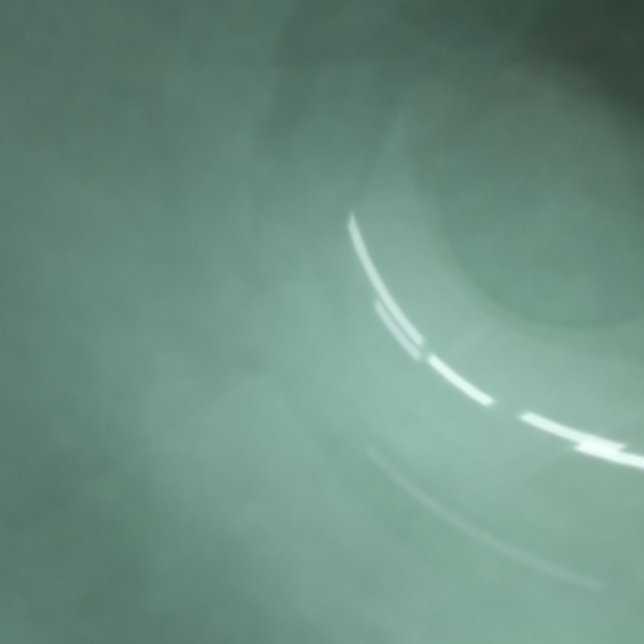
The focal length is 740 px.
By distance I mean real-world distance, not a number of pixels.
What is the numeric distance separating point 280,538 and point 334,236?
50mm

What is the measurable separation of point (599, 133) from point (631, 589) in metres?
0.070

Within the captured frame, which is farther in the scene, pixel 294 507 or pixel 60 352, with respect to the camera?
pixel 294 507

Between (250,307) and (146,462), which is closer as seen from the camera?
(146,462)

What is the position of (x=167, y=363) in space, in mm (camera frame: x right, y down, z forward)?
(-21, 6, 99)

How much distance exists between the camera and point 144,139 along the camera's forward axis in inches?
3.89

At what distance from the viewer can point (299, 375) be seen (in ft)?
0.381

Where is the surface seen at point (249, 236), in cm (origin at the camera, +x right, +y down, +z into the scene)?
(-1.2, -1.3, 11.5)

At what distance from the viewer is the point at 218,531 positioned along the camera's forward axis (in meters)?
0.093

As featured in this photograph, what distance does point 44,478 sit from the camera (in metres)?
0.076

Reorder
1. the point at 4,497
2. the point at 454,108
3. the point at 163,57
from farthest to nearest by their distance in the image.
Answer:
the point at 454,108 → the point at 163,57 → the point at 4,497

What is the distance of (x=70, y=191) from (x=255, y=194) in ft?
0.113

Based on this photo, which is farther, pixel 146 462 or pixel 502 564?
pixel 502 564

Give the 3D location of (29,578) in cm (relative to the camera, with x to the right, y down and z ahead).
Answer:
(-2.8, 2.5, 7.0)

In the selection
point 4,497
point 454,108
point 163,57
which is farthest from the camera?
point 454,108

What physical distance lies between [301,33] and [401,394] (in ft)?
0.195

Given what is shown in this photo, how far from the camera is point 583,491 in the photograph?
0.119m

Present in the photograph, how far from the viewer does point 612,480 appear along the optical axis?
0.120m

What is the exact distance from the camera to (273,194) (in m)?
0.118

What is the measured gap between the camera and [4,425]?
7.4 cm

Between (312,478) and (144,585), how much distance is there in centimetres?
3.4

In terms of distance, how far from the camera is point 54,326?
84mm

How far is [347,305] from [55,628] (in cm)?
6.9
